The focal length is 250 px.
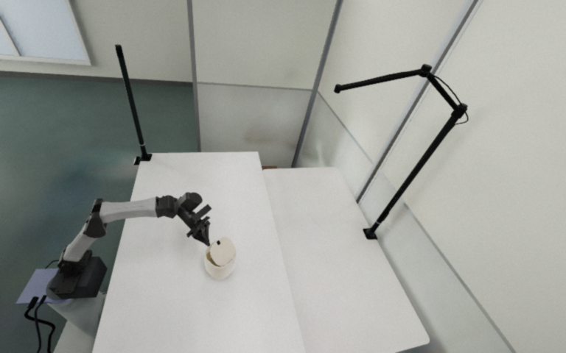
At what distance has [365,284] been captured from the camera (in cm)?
130.2

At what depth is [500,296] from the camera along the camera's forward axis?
929mm

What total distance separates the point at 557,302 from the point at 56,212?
3076 mm

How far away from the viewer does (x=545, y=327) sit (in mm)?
808

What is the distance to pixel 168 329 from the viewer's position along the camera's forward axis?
1016mm

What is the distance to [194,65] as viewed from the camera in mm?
1857

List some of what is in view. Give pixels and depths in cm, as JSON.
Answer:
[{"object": "cream trash bin", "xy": [219, 253], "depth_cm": 109.5}]

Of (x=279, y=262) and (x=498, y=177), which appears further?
(x=279, y=262)

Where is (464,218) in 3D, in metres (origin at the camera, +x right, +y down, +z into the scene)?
(0.752, 0.172, 1.035)

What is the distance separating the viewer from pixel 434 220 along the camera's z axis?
117.3 centimetres

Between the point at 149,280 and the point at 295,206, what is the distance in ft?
2.865

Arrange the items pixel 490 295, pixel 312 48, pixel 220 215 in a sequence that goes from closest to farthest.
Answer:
1. pixel 490 295
2. pixel 220 215
3. pixel 312 48

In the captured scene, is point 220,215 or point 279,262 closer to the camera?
point 279,262

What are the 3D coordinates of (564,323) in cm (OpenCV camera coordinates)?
(86.0, 44.9, 76.3)

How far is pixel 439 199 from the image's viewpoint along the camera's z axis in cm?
113.9

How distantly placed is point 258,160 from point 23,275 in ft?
5.960

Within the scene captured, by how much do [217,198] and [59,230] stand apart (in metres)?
1.496

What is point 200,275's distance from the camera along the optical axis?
1192 millimetres
